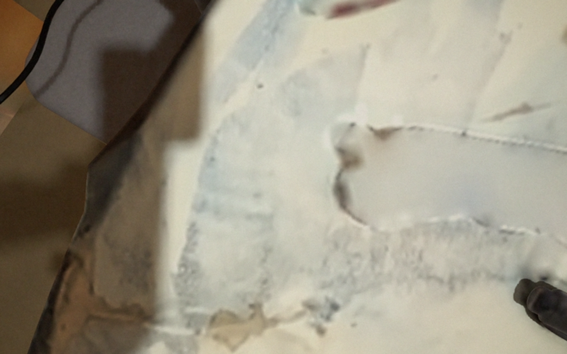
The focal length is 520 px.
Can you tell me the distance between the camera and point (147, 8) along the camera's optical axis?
733 mm

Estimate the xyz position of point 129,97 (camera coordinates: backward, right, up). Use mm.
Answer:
(-727, -213, 110)

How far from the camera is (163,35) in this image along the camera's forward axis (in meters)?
0.730

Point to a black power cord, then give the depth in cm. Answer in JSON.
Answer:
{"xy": [21, 79], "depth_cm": 40.0}

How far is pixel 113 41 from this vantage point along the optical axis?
0.732 m

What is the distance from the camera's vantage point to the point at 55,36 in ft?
2.410

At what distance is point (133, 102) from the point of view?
726 mm

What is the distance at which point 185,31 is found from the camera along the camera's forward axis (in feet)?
2.393

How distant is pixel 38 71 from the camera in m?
0.733

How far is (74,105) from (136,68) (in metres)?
0.101

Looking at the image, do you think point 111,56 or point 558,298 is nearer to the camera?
point 558,298

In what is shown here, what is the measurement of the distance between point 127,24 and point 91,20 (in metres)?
0.051

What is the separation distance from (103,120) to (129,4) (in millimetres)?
168

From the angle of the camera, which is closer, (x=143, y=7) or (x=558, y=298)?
(x=558, y=298)

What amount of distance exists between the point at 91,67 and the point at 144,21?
99 millimetres

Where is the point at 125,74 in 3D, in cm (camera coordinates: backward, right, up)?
(-72.9, -21.9, 14.3)

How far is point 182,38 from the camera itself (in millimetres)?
729

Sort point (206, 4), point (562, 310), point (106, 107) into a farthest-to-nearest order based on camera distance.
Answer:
1. point (106, 107)
2. point (206, 4)
3. point (562, 310)
